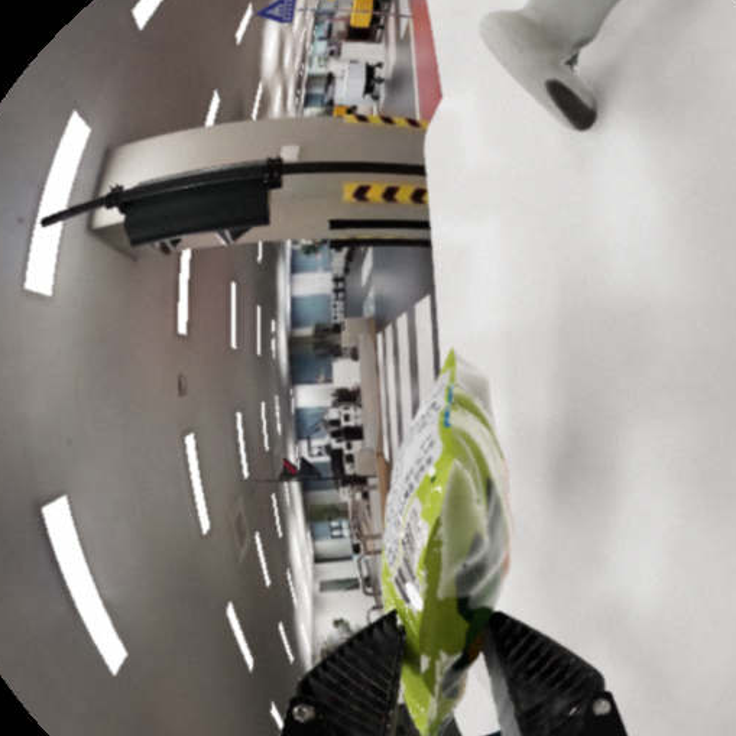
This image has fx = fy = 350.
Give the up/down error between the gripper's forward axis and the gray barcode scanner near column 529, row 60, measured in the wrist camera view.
0.249 m up

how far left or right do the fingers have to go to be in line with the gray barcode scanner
0.050 m to the right

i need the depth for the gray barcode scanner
0.121 m

